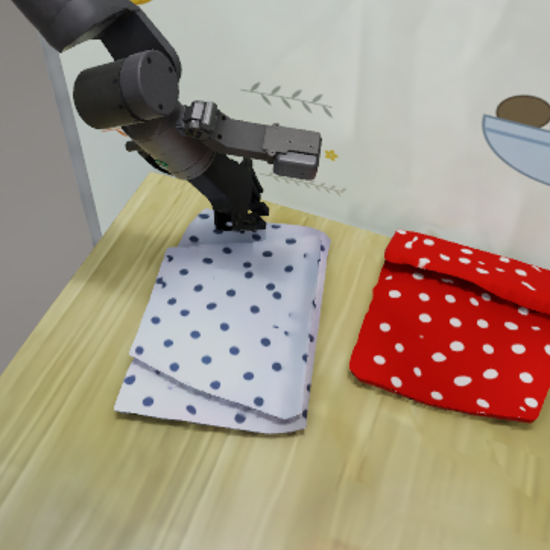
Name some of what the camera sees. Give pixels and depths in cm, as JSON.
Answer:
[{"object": "red polka dot skirt", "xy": [477, 313], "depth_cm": 73.0}, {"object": "white polka dot skirt", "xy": [249, 312], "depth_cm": 71.7}]

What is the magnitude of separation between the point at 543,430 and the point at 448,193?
0.866 feet

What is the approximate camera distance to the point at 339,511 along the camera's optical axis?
0.62m

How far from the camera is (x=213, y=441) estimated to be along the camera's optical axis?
65.2 centimetres

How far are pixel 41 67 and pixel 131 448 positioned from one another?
1.97 metres

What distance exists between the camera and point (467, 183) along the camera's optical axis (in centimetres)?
74.8

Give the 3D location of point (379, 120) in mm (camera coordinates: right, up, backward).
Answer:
(113, 170, -729)

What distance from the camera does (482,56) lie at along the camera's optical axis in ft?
2.06

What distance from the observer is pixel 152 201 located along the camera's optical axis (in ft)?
2.77

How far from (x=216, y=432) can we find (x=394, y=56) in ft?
1.33

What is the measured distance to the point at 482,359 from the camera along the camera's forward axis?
0.69 metres

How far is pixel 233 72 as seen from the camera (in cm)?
75.1

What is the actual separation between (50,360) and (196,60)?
0.37m

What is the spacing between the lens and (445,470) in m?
0.64

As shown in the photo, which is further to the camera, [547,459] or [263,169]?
[263,169]

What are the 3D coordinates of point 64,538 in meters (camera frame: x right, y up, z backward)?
(-0.181, -0.222, -0.594)
